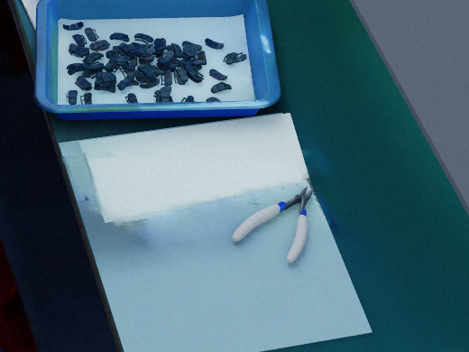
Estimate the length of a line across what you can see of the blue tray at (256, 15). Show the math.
Physical size ≈ 32.9 cm
Edges: (35, 60), (275, 60)
Size in pixels = 275 − 35 = 240 px
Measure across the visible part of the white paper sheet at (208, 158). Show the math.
Physical size ≈ 28.5 cm
Edges: (92, 182), (298, 140)
Size in pixels = √((298 − 92)² + (182 − 140)²) = 210 px
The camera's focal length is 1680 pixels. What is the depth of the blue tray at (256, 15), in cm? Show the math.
Distance from the camera = focal length × physical size ÷ size in pixels = 1680 × 32.9 ÷ 240 = 230.3 cm
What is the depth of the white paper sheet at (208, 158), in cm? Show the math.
Distance from the camera = focal length × physical size ÷ size in pixels = 1680 × 28.5 ÷ 210 = 228.0 cm
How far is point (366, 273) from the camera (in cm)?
207.0
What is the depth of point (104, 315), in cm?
298.7
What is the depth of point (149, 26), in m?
2.402
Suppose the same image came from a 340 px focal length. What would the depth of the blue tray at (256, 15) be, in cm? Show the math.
Distance from the camera = focal length × physical size ÷ size in pixels = 340 × 32.9 ÷ 240 = 46.6 cm
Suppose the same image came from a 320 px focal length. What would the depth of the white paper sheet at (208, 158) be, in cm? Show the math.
Distance from the camera = focal length × physical size ÷ size in pixels = 320 × 28.5 ÷ 210 = 43.4 cm
